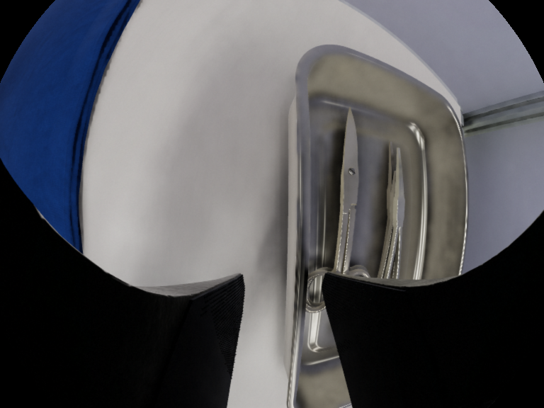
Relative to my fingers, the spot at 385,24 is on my right.
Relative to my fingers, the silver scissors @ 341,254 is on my right.
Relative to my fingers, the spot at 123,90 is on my left.
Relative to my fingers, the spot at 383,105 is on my right.
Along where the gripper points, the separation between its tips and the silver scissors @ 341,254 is 2 centimetres.
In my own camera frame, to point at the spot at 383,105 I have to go up.
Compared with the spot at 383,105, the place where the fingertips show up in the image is lower.
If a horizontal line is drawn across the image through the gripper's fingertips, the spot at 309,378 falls below it.
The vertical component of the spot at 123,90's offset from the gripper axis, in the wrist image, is 10 centimetres up.
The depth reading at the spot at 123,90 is 10 centimetres.
